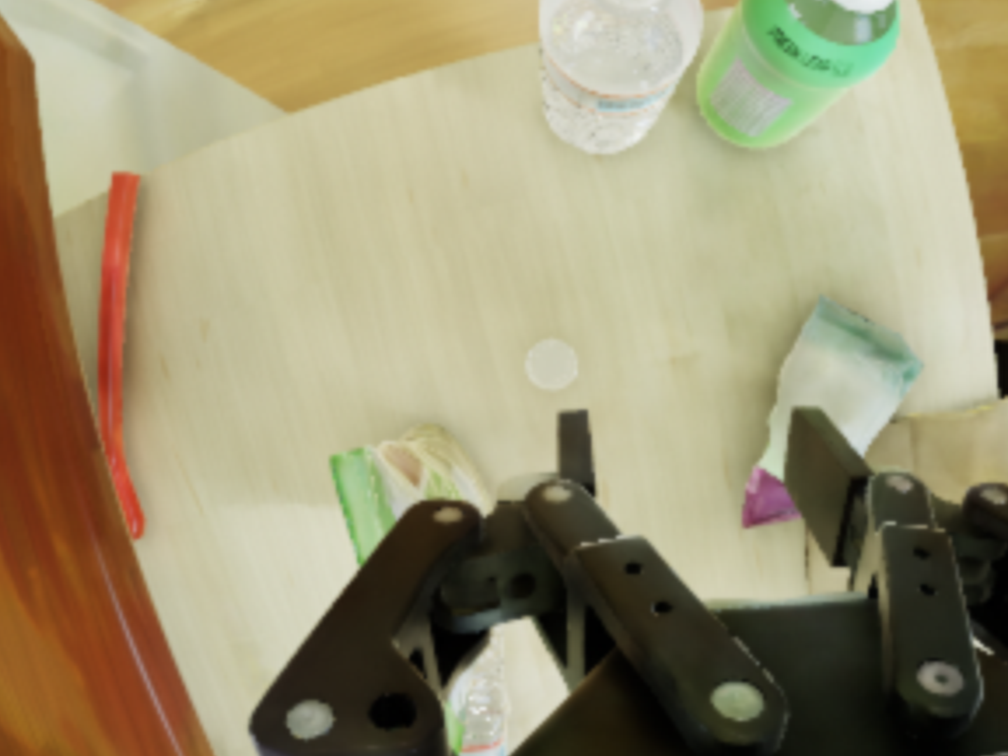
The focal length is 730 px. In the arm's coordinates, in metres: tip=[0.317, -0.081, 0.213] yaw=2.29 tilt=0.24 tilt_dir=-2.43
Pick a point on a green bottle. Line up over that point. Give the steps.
Green bottle: pixel (810, 47)
Where the gripper would land: (604, 349)
Offset right in the picture ≈ 0.069 m
Offset up in the picture ≈ 0.131 m
Picture right, in the arm's axes = (cos(yaw), sin(yaw)) = (cos(2.29), sin(2.29)) = (-0.659, 0.752)
Picture up, in the arm's axes = (-sin(yaw), cos(yaw)) = (-0.752, -0.659)
Move = offset right × picture right + offset up × picture up = 0.069 × (-0.659, 0.752) + 0.131 × (-0.752, -0.659) = (-0.144, -0.034) m
Goal = tip + move = (0.317, -0.081) + (-0.144, -0.034) = (0.173, -0.115) m
Length of the move = √((-0.144)² + (-0.034)²) = 0.148 m
Lined up before the move (within 0.02 m)? 0.148 ≥ 0.02, so no
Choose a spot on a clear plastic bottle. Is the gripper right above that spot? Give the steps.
Clear plastic bottle: pixel (614, 82)
Where the gripper would land: (604, 349)
Offset right in the picture ≈ -0.005 m
Offset up in the picture ≈ 0.116 m
Picture right, in the arm's axes = (cos(yaw), sin(yaw)) = (cos(2.29), sin(2.29)) = (-0.659, 0.752)
Picture up, in the arm's axes = (-sin(yaw), cos(yaw)) = (-0.752, -0.659)
Move = offset right × picture right + offset up × picture up = -0.005 × (-0.659, 0.752) + 0.116 × (-0.752, -0.659) = (-0.084, -0.080) m
Goal = tip + move = (0.317, -0.081) + (-0.084, -0.080) = (0.233, -0.161) m
Length of the move = √((-0.084)² + (-0.080)²) = 0.116 m
Lined up (within 0.02 m)? 0.116 ≥ 0.02, so no
